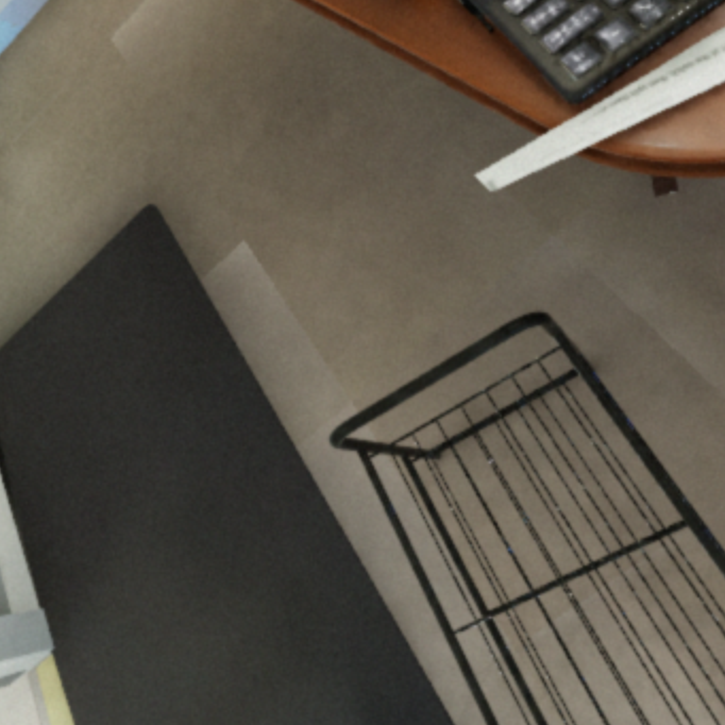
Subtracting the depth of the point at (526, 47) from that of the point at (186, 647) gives 0.95 metres.
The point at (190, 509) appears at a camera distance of 1.42 metres.
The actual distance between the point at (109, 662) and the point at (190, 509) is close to 0.34 metres.
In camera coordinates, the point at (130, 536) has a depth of 1.47 metres.
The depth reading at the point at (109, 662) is 1.45 metres.
